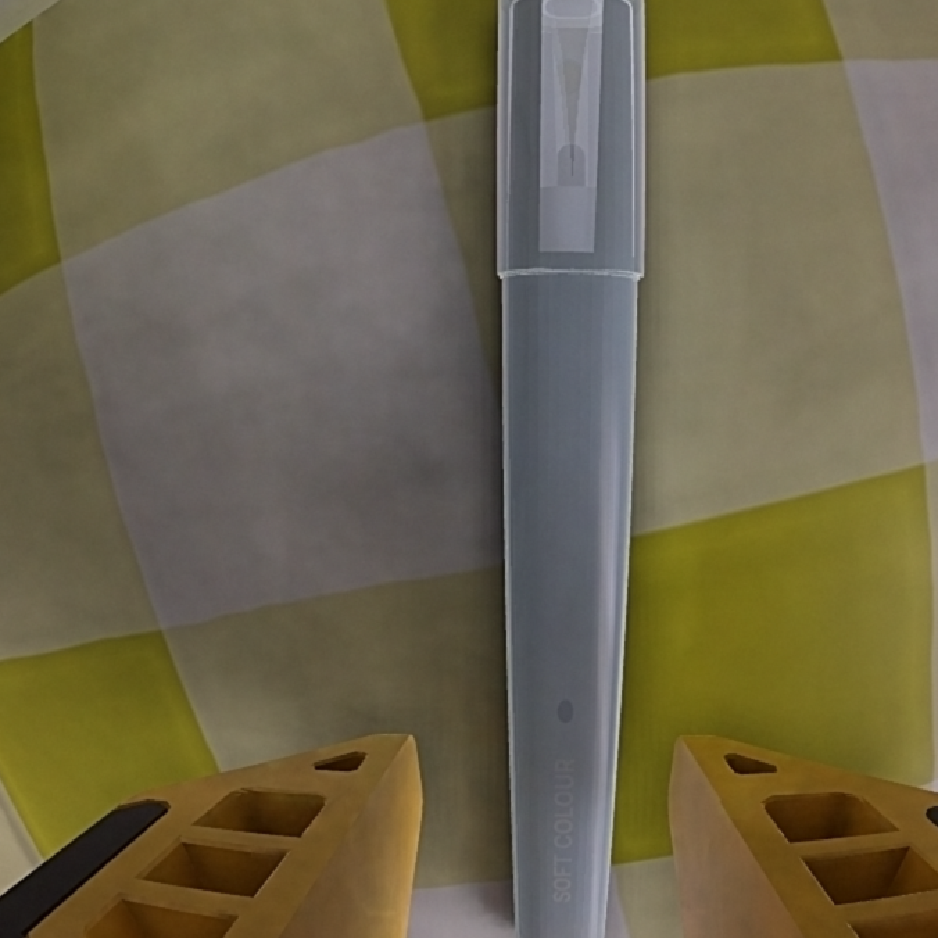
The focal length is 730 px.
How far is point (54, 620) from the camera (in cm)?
9.9
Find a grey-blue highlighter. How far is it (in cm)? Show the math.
Position in the image: (562, 844)
Edge pixels: (506, 625), (625, 625)
Size in pixels = 625 - 506 = 119 px
True size ≈ 1.4 cm
Depth = focal length × true size / size in pixels = 730 × 1.4 / 119 = 8.6 cm
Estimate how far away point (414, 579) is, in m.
0.096
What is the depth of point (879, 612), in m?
0.097
